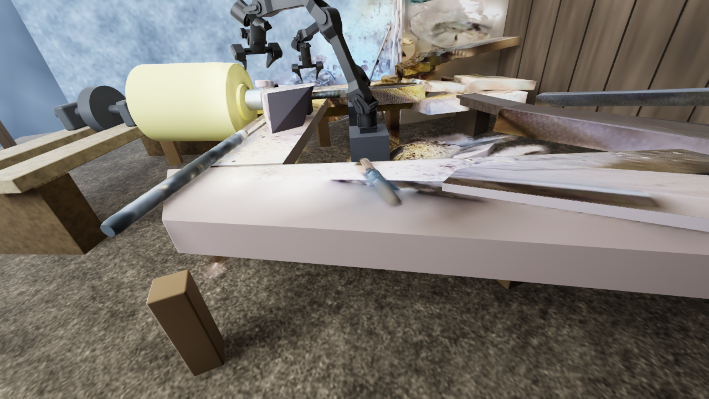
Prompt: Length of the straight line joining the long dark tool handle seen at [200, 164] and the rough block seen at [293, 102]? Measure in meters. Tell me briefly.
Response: About 0.423 metres, straight-line.

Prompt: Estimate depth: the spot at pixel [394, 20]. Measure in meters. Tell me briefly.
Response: About 2.461 metres from the camera.

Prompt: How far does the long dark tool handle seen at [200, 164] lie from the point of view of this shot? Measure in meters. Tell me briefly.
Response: I'd say 0.812 metres.

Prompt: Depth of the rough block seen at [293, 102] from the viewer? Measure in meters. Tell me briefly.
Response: About 1.072 metres.

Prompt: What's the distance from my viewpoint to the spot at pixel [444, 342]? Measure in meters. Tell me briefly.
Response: That's 0.713 metres.

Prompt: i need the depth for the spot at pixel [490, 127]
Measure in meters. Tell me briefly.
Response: Around 2.047 metres.

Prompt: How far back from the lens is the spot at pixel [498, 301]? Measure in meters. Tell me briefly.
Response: The spot at pixel [498, 301] sits about 0.809 metres away.

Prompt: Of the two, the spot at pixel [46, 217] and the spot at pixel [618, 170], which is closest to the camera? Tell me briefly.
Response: The spot at pixel [618, 170].

